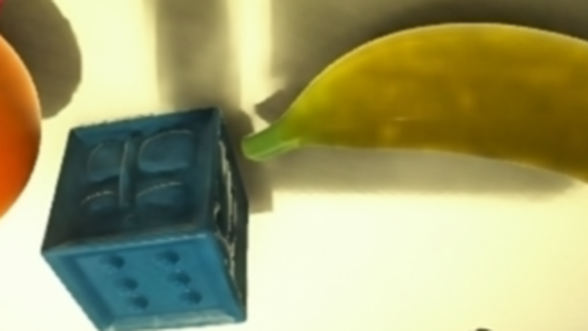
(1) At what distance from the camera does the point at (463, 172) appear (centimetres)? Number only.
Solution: 25.5
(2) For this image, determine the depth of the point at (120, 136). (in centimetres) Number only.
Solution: 22.4
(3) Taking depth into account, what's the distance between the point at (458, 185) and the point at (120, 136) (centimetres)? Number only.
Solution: 12.8
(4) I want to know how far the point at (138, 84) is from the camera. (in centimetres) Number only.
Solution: 21.5
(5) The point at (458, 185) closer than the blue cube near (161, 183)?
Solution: no
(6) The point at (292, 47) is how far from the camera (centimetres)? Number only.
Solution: 20.7
